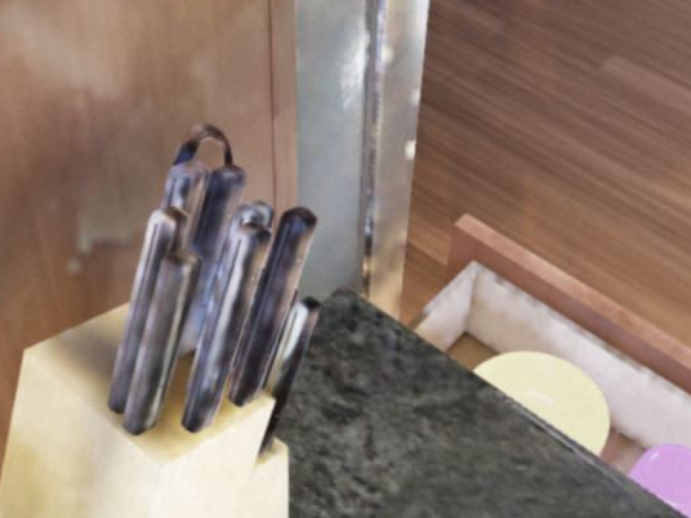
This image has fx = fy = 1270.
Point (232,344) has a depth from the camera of six hundred twenty-nine millimetres.
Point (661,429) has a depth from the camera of one thousand seventy-four millimetres.
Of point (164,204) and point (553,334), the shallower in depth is point (164,204).
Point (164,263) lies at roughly five hundred ninety millimetres from the camera.
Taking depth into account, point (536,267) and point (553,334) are fifty-nine millimetres apart.
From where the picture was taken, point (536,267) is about one thousand eighty-two millimetres away.
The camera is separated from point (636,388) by one thousand sixty-three millimetres.
